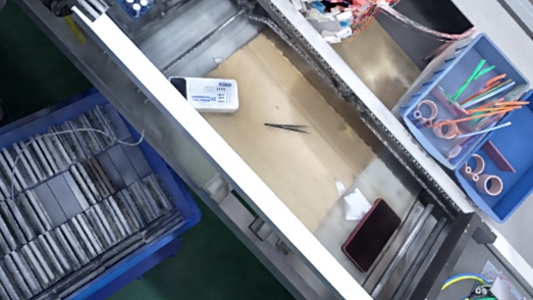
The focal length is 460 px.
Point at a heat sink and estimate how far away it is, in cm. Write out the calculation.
Pixel: (100, 225)
Opposite edges: (92, 207), (113, 244)
Size in the image = √((113 − 92)² + (244 − 207)²) = 43 px
Actual size ≈ 11.1 cm
Depth = focal length × actual size ÷ size in the image = 460 × 11.1 ÷ 43 = 118.7 cm
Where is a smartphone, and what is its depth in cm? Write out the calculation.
Pixel: (379, 233)
Opposite edges: (357, 224), (385, 245)
Size in the image = √((385 − 357)² + (245 − 224)²) = 35 px
Actual size ≈ 8.2 cm
Depth = focal length × actual size ÷ size in the image = 460 × 8.2 ÷ 35 = 107.8 cm
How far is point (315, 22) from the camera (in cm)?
106.9
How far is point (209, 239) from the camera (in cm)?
151.9
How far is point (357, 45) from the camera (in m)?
1.199
